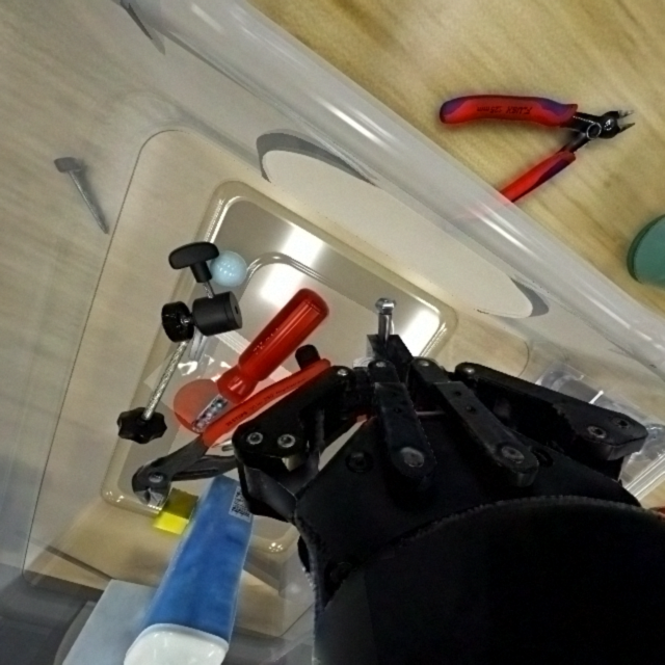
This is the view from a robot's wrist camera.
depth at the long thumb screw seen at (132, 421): 0.23 m
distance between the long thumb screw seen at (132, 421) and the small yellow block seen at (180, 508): 0.11 m
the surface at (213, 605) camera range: 0.20 m
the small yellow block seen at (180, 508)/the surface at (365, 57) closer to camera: the surface at (365, 57)
